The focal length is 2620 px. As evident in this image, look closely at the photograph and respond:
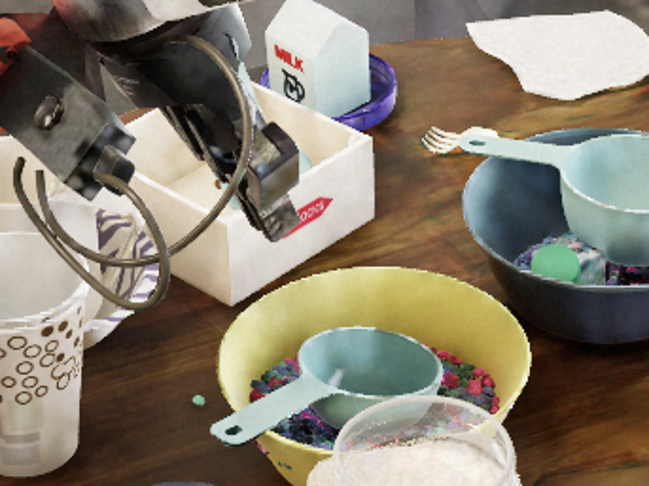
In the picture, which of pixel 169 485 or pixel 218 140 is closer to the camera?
pixel 218 140

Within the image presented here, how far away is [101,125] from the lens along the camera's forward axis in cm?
123.0

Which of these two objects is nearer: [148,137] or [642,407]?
[642,407]

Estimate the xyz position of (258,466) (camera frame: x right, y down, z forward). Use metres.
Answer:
(-0.038, 0.128, 1.496)

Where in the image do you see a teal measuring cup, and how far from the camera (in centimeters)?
(352, 360), 151.2 centimeters

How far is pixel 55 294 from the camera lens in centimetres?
149.5

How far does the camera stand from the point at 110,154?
1.23m

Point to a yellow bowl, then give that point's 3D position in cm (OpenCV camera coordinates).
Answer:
(472,311), at (8.5, 3.9, 151.7)

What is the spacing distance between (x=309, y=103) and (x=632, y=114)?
222 millimetres

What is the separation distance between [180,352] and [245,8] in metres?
1.17

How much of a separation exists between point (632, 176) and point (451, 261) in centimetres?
12.6

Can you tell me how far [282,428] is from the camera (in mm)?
1466

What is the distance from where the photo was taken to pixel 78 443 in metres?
1.52

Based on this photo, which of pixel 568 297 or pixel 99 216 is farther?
pixel 99 216

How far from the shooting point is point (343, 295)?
1538 millimetres

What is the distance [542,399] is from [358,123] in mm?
314

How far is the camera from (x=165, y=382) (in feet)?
5.12

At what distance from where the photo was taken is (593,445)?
4.933 ft

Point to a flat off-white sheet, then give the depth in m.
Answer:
(612, 61), 1.842 m

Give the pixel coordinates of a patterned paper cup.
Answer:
[8, 392]

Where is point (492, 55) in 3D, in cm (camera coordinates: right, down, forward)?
(12.0, -13.3, 186.5)
